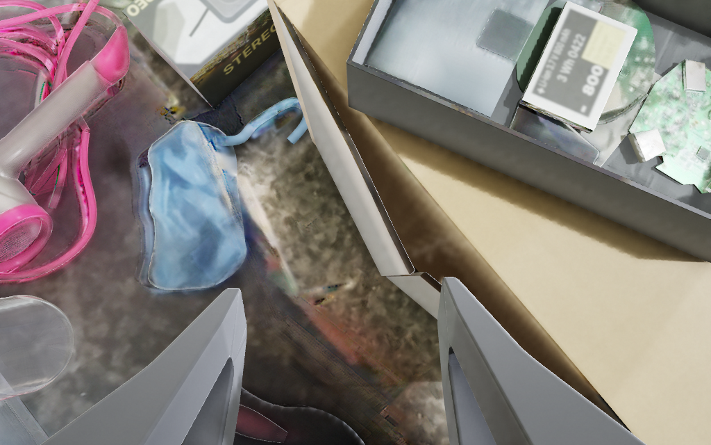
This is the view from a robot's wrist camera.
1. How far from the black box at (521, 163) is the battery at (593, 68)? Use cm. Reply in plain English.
The segment joining the battery at (593, 68) and the black box at (521, 163) has a length of 5.4 centimetres.
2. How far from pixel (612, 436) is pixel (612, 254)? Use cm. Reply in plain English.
The segment joining pixel (612, 254) and pixel (612, 436) has a length of 20.8 centimetres.
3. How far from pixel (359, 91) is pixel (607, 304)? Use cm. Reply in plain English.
The segment joining pixel (607, 304) and pixel (359, 91) has a length of 14.8 centimetres.
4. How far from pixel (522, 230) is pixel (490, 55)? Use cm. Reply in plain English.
The segment joining pixel (490, 55) and pixel (522, 230) has a length of 8.0 centimetres.
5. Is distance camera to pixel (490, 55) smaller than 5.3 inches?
No
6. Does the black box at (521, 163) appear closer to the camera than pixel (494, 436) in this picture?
No
